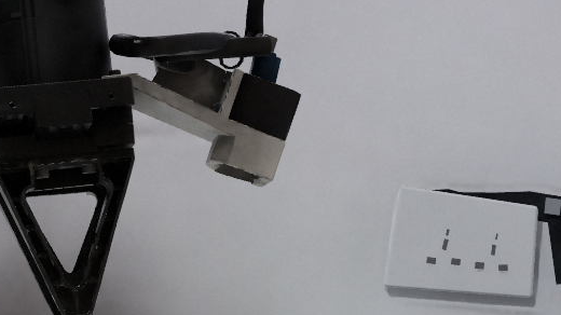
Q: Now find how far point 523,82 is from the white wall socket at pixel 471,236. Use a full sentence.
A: The distance separating the white wall socket at pixel 471,236 and point 523,82 is roughly 0.13 metres.
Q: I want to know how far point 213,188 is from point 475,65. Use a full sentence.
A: The straight-line distance between point 213,188 and point 475,65 is 0.22 metres.
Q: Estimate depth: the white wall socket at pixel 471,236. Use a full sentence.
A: Relative to the camera, the white wall socket at pixel 471,236 sits at a depth of 1.33 metres.
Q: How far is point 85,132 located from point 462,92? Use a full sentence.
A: Measured point to point, point 85,132 and point 462,92 are 0.59 metres apart.
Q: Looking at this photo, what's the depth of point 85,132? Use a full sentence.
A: The range from the camera to point 85,132 is 0.79 metres.
